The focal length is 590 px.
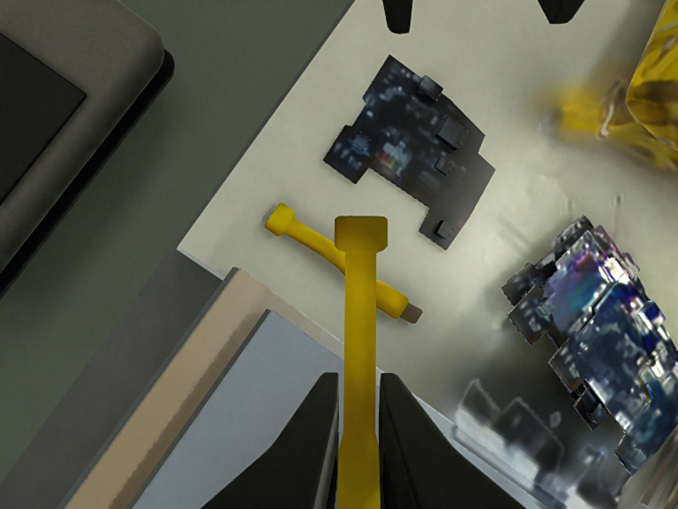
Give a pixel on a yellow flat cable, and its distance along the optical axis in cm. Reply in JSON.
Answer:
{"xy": [350, 234], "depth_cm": 11.9}

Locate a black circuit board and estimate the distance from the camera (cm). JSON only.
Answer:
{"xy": [412, 150], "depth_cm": 22.7}

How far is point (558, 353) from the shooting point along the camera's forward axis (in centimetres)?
21.6

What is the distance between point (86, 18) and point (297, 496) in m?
0.85

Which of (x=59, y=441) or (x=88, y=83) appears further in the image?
(x=88, y=83)

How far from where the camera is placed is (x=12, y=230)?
0.75m

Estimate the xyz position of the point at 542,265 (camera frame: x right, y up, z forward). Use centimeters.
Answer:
(8.0, -0.4, 23.5)

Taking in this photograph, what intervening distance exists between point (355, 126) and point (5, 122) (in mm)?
675

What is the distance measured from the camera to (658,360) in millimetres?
229

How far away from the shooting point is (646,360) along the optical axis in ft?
0.76

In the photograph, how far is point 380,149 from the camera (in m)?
0.22

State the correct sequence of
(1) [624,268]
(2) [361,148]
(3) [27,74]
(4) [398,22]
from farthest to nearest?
(3) [27,74], (1) [624,268], (2) [361,148], (4) [398,22]

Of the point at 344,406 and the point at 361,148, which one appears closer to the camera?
the point at 344,406

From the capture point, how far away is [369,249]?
0.392ft

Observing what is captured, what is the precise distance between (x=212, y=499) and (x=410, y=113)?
186 mm

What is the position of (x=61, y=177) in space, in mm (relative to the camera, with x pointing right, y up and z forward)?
(-362, 101, 776)

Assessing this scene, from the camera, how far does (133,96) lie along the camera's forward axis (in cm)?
82.0

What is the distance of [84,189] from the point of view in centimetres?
87.8

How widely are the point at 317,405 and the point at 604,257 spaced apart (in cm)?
17.7
